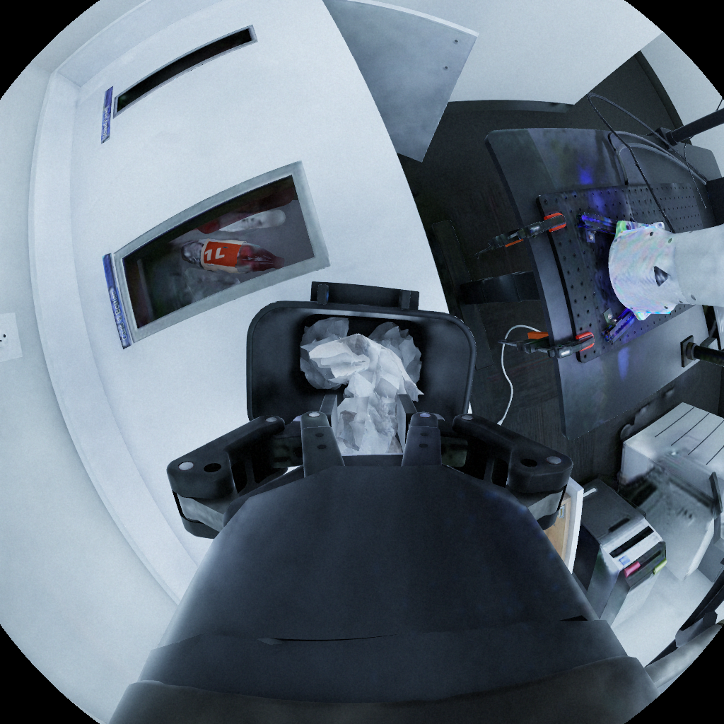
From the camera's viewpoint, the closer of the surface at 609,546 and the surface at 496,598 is the surface at 496,598.
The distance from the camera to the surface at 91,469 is 34.4 centimetres.
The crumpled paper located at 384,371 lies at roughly 17.6 centimetres from the camera.
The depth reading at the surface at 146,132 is 34.0 centimetres.
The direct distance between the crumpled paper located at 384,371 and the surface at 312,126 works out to 39.8 centimetres.
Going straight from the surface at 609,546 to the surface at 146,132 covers 201.3 centimetres.
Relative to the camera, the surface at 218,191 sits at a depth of 36.8 centimetres.
